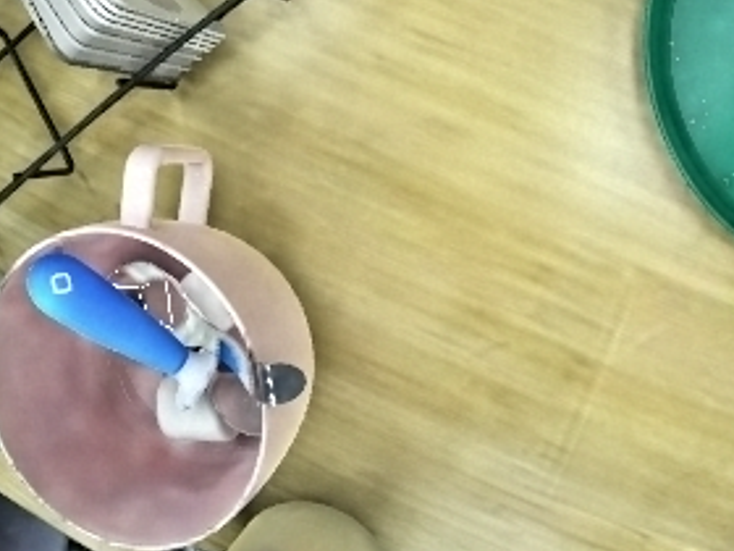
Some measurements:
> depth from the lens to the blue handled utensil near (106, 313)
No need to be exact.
about 31 centimetres
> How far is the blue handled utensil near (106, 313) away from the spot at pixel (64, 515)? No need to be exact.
about 8 centimetres
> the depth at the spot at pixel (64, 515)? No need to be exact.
about 32 centimetres
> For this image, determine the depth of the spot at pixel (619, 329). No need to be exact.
about 34 centimetres
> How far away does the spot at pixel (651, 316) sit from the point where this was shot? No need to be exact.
about 34 centimetres
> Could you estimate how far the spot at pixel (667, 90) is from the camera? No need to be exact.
about 32 centimetres
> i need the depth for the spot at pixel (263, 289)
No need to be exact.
about 31 centimetres
